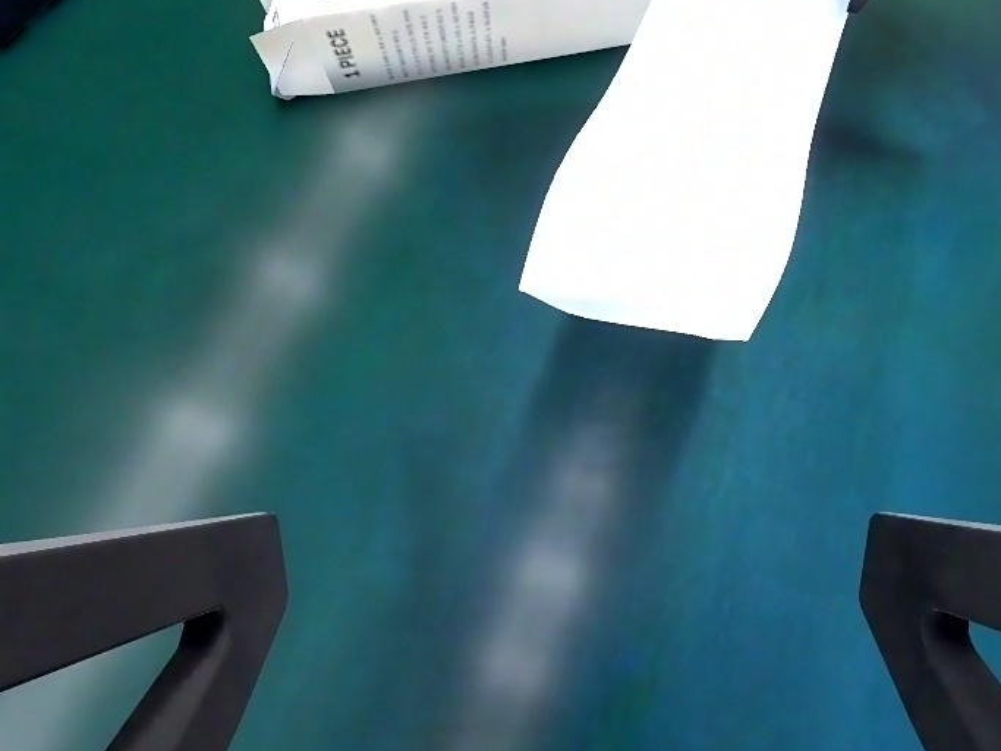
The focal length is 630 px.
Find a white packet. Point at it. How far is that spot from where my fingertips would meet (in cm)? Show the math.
Where the fingertips would meet: pixel (573, 556), depth ~ 8.8 cm
White packet: pixel (676, 198), depth ~ 13.3 cm
Ahead = object depth - fingertip depth = 13.3 - 8.8 = 4.5 cm
Right of the fingertips ~ 2.3 cm
Down from the fingertips ~ -6.5 cm
Total distance = sqrt(ahead**2 + right**2 + down**2) = sqrt(4.5**2 + 2.3**2 + (-6.5)**2) = 8.2 cm
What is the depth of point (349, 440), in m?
0.227
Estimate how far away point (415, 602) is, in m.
0.210
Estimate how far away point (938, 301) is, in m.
0.250
